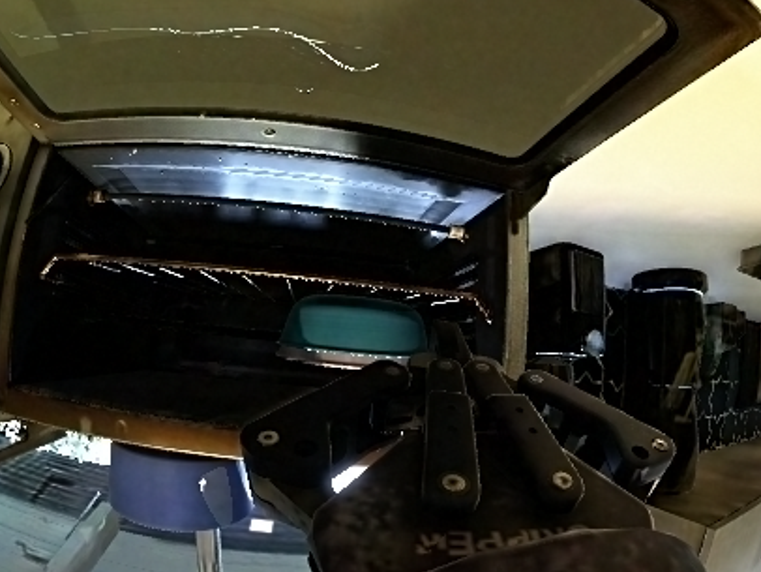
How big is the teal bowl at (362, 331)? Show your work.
Actual span ≈ 9.5 cm
Edges: (288, 316), (425, 330)
Span in pixels = √((425 - 288)² + (330 - 316)²) = 138 px
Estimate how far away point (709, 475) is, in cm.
63.4
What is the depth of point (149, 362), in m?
0.425
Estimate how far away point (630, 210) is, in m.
0.385
